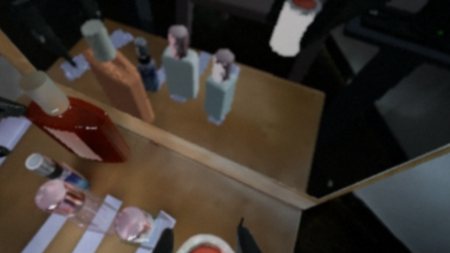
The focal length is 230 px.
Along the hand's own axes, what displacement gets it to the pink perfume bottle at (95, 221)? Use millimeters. Left by 83mm, down by 65mm and forward by 58mm
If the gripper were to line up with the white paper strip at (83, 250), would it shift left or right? Left
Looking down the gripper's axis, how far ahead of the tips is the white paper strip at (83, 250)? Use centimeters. 7.6cm
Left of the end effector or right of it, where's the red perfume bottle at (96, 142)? Left
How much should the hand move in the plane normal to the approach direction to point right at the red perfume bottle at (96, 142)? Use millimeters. Left by 101mm and down by 32mm
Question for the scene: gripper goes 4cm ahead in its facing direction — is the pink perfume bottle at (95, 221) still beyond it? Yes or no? Yes
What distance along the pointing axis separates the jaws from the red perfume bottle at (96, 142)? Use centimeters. 11.3cm
